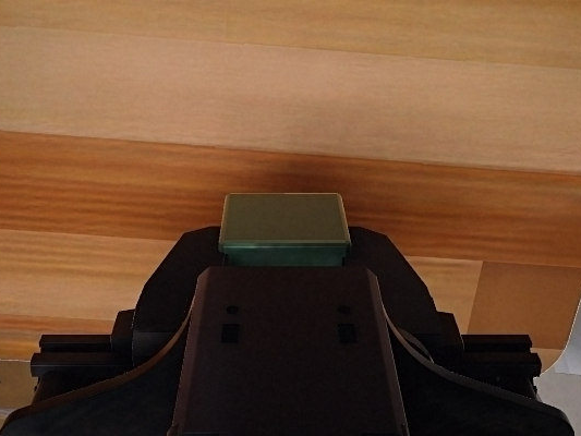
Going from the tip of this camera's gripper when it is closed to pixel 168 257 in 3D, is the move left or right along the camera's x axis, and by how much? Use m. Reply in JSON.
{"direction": "left", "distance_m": 0.026}

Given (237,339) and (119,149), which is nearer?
(237,339)

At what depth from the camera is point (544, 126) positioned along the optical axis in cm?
22.4

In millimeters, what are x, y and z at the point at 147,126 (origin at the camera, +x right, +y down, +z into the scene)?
(-40, -25, 221)

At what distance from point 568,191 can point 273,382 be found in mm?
157

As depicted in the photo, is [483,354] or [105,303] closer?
[483,354]

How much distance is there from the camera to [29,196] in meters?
0.230

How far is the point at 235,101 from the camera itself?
21.9cm

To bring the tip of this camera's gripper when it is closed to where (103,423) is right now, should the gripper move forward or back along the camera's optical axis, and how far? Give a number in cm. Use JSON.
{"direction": "back", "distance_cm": 6.1}

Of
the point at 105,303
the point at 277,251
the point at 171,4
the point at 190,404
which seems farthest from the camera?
the point at 105,303

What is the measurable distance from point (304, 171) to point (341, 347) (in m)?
0.123

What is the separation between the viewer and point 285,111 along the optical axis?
0.220m

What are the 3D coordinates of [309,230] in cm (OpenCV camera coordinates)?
(0.4, 0.3, 18.6)

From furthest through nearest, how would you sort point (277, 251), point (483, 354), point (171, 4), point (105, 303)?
point (105, 303) → point (171, 4) → point (277, 251) → point (483, 354)

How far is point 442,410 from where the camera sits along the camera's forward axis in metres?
0.139

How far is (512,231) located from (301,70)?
0.081 meters

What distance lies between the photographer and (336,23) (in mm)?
210

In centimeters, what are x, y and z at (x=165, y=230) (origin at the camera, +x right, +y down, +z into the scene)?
(-3.7, 0.4, 23.6)

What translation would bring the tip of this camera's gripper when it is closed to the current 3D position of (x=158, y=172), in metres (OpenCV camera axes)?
(-0.036, -0.024, 0.026)

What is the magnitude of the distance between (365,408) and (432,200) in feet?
0.465

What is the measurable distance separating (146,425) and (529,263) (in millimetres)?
145

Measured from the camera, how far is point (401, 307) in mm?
159

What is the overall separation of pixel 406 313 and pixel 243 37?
92 mm

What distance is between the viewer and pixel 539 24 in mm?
212

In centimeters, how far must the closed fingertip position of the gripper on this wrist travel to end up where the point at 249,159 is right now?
3.9

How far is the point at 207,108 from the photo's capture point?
21.9cm

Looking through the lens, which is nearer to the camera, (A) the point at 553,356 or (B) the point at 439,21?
(B) the point at 439,21
